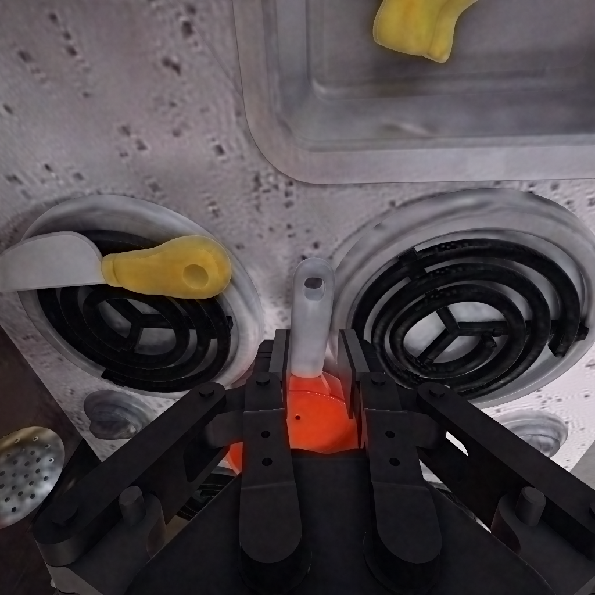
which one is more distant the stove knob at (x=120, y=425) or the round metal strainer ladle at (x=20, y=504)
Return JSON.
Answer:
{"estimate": "stove knob"}
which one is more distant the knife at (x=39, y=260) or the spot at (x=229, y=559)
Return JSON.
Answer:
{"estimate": "knife at (x=39, y=260)"}
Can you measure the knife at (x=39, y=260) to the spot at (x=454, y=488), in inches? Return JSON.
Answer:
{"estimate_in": 7.4}
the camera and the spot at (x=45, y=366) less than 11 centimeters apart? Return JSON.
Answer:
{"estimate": false}
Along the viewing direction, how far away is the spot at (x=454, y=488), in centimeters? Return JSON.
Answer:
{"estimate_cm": 10.8}
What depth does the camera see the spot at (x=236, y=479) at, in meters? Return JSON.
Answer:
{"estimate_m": 0.088}
